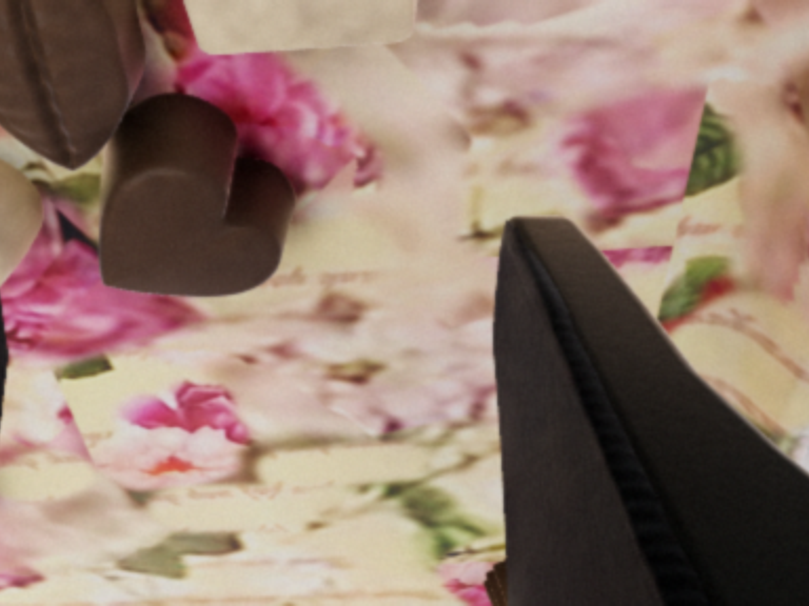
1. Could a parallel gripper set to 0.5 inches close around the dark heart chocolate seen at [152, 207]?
no
